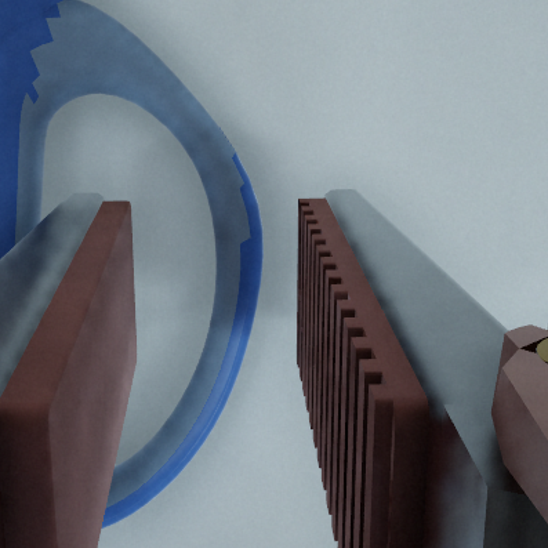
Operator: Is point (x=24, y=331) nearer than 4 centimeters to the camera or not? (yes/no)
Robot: No.
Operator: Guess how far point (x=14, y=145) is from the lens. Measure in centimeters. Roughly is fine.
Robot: ~11 centimeters.
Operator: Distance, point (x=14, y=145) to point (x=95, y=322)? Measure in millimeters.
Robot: ~42 millimeters.
